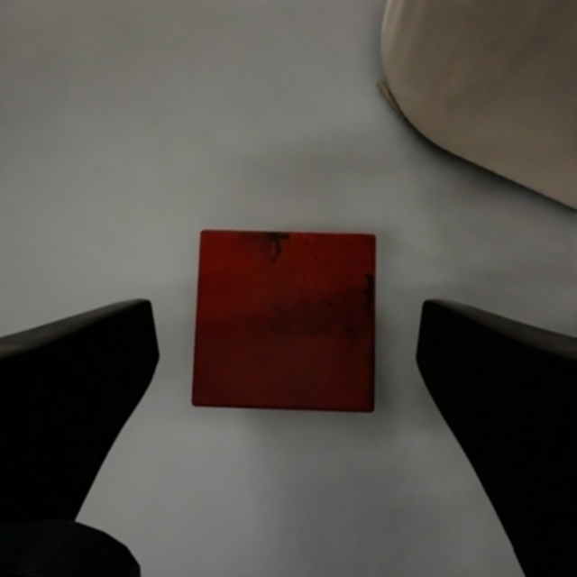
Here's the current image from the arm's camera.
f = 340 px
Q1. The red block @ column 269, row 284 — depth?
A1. Approximately 9 centimeters.

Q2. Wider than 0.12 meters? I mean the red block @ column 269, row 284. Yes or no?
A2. no

